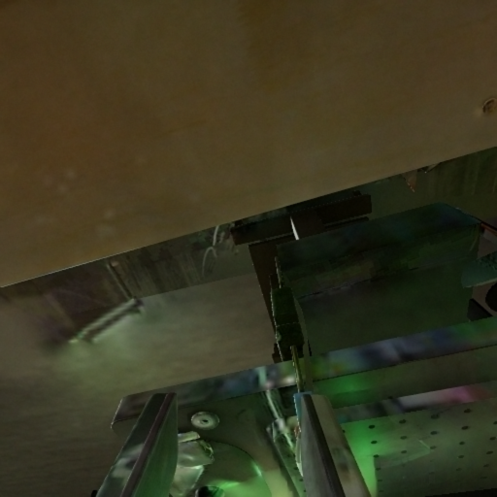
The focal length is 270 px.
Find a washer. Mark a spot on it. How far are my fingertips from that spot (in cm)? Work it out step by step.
Where the fingertips would meet: pixel (240, 429), depth ≈ 7.2 cm
Washer: pixel (204, 415), depth ≈ 24.1 cm
Ahead = object depth − fingertip depth = 24.1 − 7.2 = 16.9 cm
Right of the fingertips ≈ -3.7 cm
Down from the fingertips ≈ 10.0 cm
Distance = √(ahead² + right² + down²) = √(16.9² + (-3.7)² + 10.0²) = 20.0 cm
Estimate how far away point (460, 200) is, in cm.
108.6
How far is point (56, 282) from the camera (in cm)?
126.5
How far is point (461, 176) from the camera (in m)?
1.040
